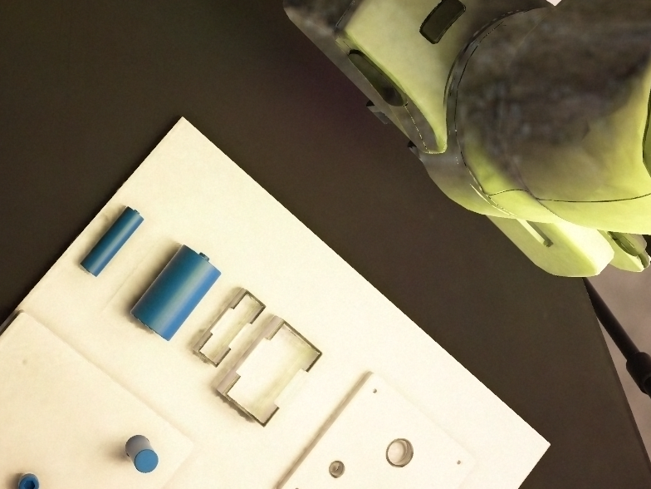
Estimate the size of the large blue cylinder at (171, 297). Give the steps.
Physical size ≈ 6.2 cm
Edge pixels: (148, 327), (205, 255)
Size in pixels = √((205 − 148)² + (327 − 255)²) = 92 px
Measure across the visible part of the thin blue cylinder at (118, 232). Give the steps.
Physical size ≈ 5.1 cm
Edge pixels: (87, 270), (137, 211)
Size in pixels = √((137 − 87)² + (270 − 211)²) = 77 px
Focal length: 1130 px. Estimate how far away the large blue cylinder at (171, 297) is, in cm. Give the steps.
Distance = focal length × physical size / size in pixels = 1130 × 6.2 / 92 = 76.2 cm
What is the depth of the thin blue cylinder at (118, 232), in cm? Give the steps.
Distance = focal length × physical size / size in pixels = 1130 × 5.1 / 77 = 74.8 cm
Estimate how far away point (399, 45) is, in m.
0.460
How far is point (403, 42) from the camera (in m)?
0.461
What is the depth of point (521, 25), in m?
0.443
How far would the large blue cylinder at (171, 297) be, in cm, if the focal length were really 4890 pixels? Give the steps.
Distance = focal length × physical size / size in pixels = 4890 × 6.2 / 92 = 329.5 cm
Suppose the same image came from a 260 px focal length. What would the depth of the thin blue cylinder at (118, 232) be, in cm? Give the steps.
Distance = focal length × physical size / size in pixels = 260 × 5.1 / 77 = 17.2 cm
